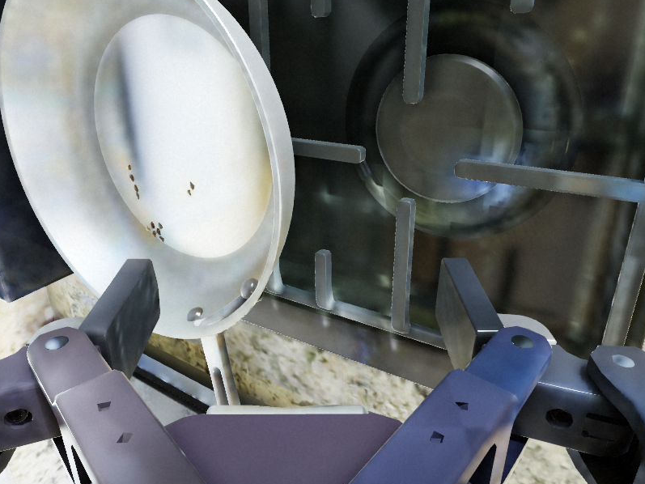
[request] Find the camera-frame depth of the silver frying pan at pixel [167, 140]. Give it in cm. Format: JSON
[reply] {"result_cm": 37.2}
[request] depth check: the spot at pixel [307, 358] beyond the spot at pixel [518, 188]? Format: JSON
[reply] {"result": true}
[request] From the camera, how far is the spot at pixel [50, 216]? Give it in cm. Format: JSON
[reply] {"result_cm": 41.4}
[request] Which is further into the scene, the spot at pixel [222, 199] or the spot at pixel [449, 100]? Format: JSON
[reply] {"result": "spot at pixel [222, 199]"}
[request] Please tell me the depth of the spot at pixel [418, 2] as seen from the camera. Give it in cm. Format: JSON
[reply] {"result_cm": 24.5}
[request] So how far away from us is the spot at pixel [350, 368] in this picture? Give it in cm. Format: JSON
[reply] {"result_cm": 39.9}
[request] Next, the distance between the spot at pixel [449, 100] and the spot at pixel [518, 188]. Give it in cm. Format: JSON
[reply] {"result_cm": 6.5}
